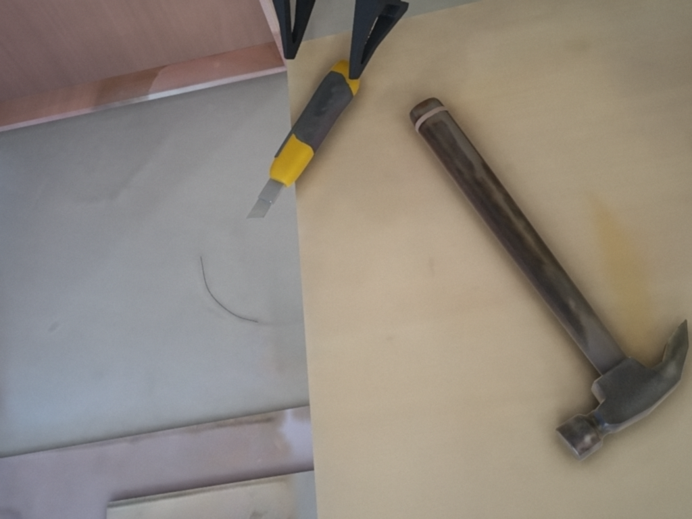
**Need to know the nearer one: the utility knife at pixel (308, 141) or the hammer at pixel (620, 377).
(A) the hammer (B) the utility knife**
A

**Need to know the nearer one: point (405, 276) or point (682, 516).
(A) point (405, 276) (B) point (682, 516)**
B

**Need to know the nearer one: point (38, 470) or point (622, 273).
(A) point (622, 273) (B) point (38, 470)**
A

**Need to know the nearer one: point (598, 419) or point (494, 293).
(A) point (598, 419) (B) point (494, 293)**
A

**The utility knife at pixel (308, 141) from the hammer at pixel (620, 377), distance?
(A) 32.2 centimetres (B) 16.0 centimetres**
A

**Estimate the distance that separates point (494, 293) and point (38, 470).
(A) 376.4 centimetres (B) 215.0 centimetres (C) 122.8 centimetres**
C

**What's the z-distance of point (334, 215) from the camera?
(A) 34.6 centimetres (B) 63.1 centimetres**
B

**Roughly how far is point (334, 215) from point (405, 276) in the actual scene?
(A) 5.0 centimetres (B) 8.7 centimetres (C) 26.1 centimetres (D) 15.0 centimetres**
B

